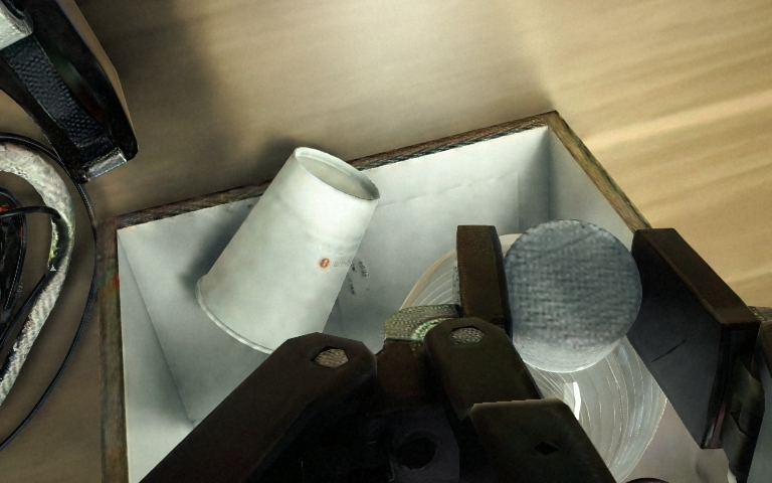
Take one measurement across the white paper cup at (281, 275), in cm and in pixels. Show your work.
Physical size ~ 13.0 cm
Edges: (235, 338), (359, 171)
Size in pixels = sqrt((359 - 235)**2 + (338 - 171)**2) = 208 px
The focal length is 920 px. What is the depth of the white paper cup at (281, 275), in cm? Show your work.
Distance from the camera = focal length * physical size / size in pixels = 920 * 13.0 / 208 = 57.5 cm
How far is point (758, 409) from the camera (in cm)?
12.6
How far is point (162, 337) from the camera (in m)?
0.64
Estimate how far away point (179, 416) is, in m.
0.64
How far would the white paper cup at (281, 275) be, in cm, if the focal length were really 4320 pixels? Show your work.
Distance from the camera = focal length * physical size / size in pixels = 4320 * 13.0 / 208 = 270.0 cm
